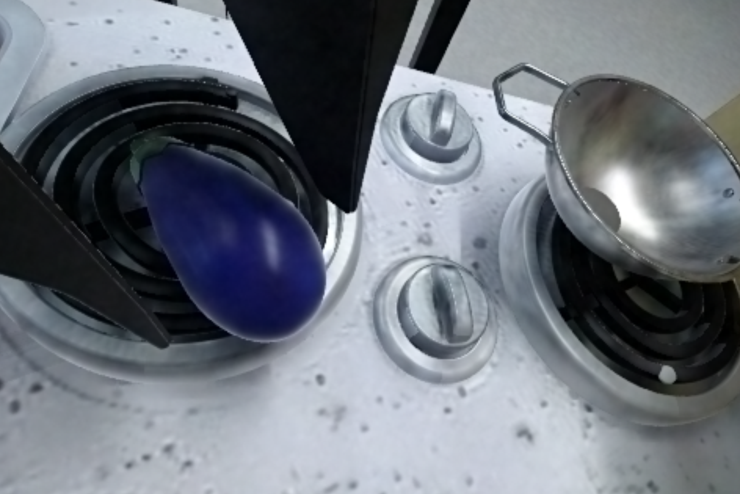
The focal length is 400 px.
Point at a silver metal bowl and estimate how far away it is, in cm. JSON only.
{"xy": [645, 206], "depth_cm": 19.1}
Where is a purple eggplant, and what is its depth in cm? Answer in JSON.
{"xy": [218, 225], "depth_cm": 9.8}
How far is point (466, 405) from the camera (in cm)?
15.8
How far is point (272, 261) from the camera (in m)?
0.098
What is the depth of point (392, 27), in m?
0.075
